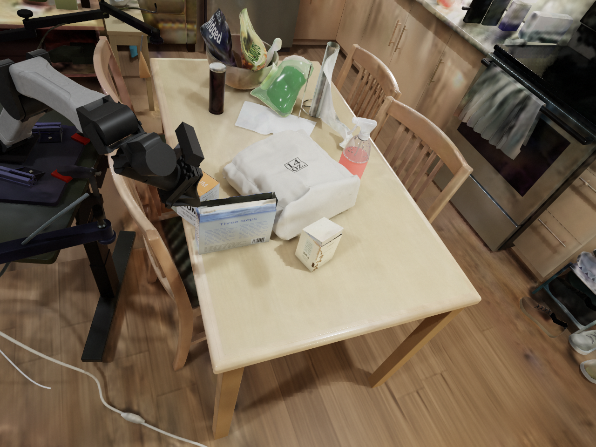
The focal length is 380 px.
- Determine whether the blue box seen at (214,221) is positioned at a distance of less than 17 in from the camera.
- no
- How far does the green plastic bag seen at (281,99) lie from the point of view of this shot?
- 56.0 in
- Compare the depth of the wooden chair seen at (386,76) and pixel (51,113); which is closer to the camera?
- pixel (51,113)
